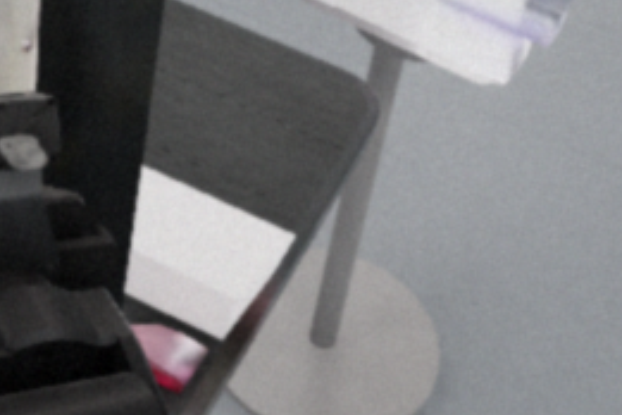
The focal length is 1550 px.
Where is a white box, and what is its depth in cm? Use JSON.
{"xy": [198, 246], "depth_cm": 108.3}
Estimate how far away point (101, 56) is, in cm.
78.9
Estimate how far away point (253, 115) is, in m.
1.256
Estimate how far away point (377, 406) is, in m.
1.906
